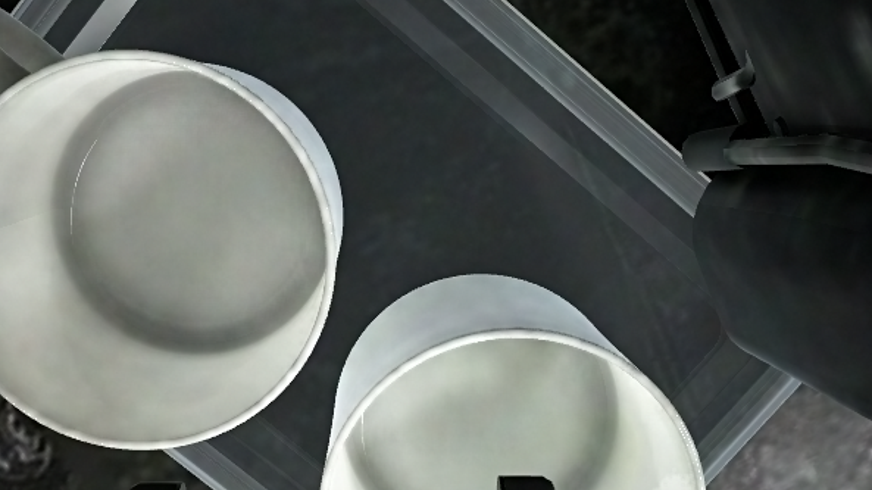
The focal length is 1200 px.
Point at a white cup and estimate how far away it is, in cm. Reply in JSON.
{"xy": [127, 184], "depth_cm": 31.2}
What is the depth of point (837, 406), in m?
0.333
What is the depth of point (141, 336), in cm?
31.6
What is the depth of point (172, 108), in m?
0.308
